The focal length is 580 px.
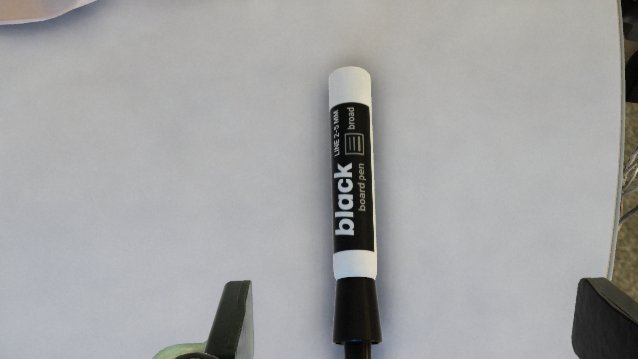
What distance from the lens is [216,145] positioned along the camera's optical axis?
0.257m

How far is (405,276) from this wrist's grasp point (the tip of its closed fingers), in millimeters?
73

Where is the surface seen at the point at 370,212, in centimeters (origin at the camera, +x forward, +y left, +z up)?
(23.1, -2.0, -1.3)

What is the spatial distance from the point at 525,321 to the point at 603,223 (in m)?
0.056

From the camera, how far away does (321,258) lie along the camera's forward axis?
0.240 meters

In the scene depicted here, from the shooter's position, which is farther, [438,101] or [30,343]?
[438,101]

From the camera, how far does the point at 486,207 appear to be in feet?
0.821

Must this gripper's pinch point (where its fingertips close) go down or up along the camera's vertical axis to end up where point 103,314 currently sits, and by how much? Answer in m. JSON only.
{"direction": "down", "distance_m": 0.022}

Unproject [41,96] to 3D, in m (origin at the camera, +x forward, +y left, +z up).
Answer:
(0.263, 0.125, 0.037)

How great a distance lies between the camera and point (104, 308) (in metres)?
0.231

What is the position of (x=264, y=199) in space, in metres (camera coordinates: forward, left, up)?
(0.249, 0.023, -0.009)

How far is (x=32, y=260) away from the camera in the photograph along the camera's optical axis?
23.7 cm

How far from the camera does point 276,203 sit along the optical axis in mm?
248

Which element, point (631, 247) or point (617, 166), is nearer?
point (617, 166)

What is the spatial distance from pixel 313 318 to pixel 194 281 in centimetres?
5.0

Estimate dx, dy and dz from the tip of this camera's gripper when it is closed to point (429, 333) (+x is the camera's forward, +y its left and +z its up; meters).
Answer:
(0.065, -0.019, -0.029)

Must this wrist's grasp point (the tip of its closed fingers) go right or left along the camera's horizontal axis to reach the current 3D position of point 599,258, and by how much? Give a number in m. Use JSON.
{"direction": "right", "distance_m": 0.092}

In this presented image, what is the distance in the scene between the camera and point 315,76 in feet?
0.887

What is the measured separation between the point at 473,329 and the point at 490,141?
0.274 feet

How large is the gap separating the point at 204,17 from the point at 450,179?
138 millimetres

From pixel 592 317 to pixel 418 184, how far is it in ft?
0.380

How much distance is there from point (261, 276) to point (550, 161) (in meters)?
0.136

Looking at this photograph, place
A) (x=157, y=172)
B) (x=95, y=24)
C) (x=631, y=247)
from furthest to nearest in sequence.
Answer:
(x=631, y=247) > (x=95, y=24) > (x=157, y=172)

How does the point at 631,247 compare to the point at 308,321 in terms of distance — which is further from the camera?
the point at 631,247

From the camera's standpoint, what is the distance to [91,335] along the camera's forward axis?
0.227 metres

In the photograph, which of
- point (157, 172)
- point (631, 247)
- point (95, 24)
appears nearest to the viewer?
point (157, 172)

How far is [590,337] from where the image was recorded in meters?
0.146
